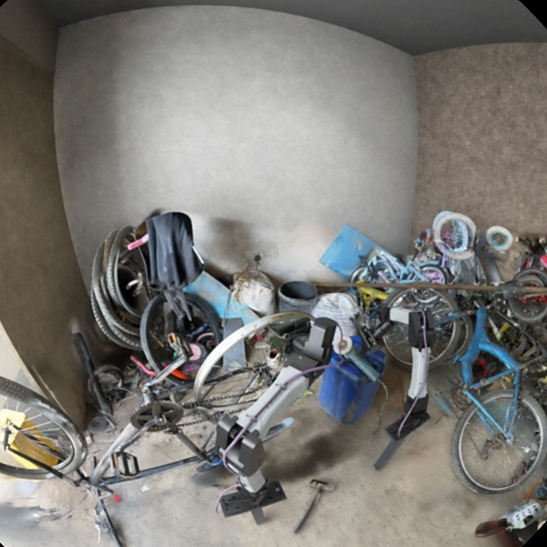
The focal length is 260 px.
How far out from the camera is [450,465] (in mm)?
914

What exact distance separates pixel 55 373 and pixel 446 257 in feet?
9.564

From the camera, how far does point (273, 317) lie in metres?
0.819

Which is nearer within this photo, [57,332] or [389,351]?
[57,332]

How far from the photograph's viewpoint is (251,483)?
500mm

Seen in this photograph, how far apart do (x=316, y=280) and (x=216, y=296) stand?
3.496 feet

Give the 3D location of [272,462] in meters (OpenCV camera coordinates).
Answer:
(0.006, 0.988, 1.105)

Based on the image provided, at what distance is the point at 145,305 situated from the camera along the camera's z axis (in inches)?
78.37

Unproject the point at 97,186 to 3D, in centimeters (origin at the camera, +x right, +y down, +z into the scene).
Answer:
(-125.9, -63.3, 149.1)

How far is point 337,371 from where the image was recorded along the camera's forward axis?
1.190m

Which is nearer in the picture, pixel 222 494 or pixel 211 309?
pixel 222 494

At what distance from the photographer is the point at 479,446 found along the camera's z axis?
3.125 ft

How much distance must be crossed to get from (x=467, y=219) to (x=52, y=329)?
9.649 ft

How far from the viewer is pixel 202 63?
140.9cm

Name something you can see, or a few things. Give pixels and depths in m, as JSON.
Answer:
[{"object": "black tyre", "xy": [150, 351], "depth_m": 1.335}, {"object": "hammer", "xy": [327, 487], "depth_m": 0.926}, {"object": "pale blue bicycle", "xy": [404, 270], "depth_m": 2.131}, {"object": "grey green angle grinder", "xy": [355, 353], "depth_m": 1.183}]

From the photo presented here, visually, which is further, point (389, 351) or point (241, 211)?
point (241, 211)

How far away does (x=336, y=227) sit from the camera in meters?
2.412

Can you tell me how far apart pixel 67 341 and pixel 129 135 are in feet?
4.841
